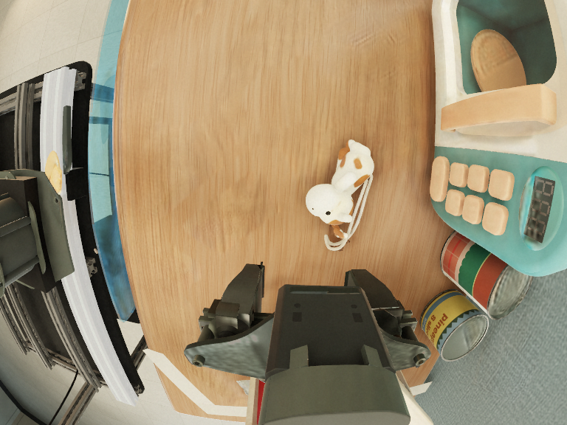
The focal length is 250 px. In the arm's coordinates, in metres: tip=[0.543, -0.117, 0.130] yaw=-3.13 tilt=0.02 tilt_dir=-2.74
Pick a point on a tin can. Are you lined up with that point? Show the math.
Tin can: pixel (445, 313)
Going straight down, the gripper lands at: (296, 239)
Error right in the image ≈ 0.152 m
Error up in the image ≈ -0.075 m
Image right, in the arm's axes = (cos(yaw), sin(yaw)) = (cos(-3.13), sin(-3.13)) = (-1.000, -0.012)
Image up, in the arm's axes = (-sin(yaw), cos(yaw)) = (0.012, -1.000)
Move = error right * image right + error up * image up = 0.152 * (-1.000, -0.012) + (-0.075) * (0.012, -1.000) = (-0.153, 0.073) m
Target = tip + move = (0.543, -0.117) + (-0.153, 0.073) = (0.390, -0.044) m
Distance to move = sqrt((-0.153)^2 + 0.073^2) = 0.170 m
Lined up (within 0.02 m)? 0.170 >= 0.02, so no
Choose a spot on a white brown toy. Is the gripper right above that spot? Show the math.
White brown toy: pixel (339, 203)
Going straight down, the gripper lands at: (296, 239)
Error right in the image ≈ 0.028 m
Error up in the image ≈ 0.039 m
Image right, in the arm's axes = (cos(yaw), sin(yaw)) = (cos(-3.13), sin(-3.13)) = (-1.000, -0.012)
Image up, in the arm's axes = (-sin(yaw), cos(yaw)) = (0.012, -1.000)
Move = error right * image right + error up * image up = 0.028 * (-1.000, -0.012) + 0.039 * (0.012, -1.000) = (-0.028, -0.039) m
Target = tip + move = (0.543, -0.117) + (-0.028, -0.039) = (0.515, -0.156) m
Distance to move = sqrt((-0.028)^2 + (-0.039)^2) = 0.048 m
Lined up (within 0.02 m)? 0.048 >= 0.02, so no
